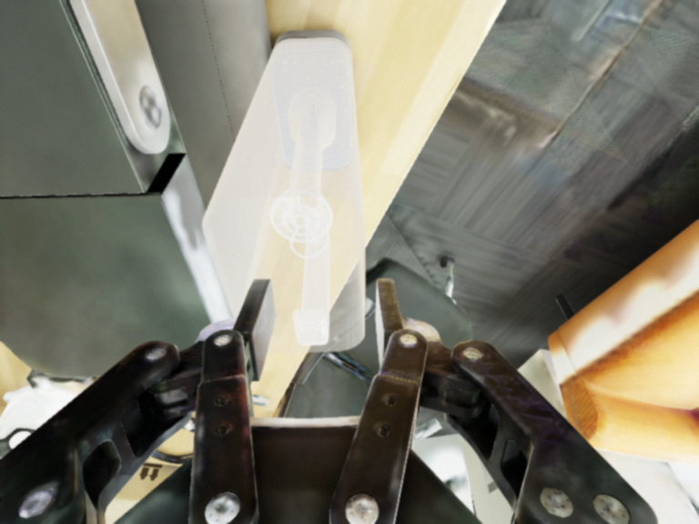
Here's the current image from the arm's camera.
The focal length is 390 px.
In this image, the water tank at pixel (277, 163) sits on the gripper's left.
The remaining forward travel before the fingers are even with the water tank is 54 millimeters.
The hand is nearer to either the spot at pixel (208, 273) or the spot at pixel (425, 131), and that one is the spot at pixel (208, 273).
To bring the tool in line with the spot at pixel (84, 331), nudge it left.
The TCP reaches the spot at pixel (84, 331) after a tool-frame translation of 133 millimeters left, 40 millimeters down and 28 millimeters forward.
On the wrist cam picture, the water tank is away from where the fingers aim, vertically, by 45 millimeters up.
